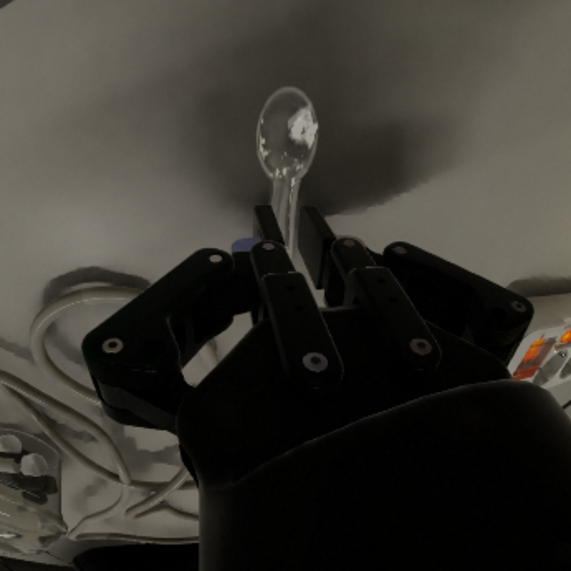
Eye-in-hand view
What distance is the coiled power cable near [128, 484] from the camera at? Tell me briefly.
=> It's about 24.3 centimeters away.
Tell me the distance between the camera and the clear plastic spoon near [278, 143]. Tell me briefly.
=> It's 15.2 centimeters away.
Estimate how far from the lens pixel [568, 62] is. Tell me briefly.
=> I'd say 15.7 centimeters.
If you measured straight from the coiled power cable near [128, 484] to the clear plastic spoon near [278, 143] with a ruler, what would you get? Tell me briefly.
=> Close to 25.6 centimeters.
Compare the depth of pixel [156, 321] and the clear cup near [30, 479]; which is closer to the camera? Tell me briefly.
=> I'd say pixel [156, 321].
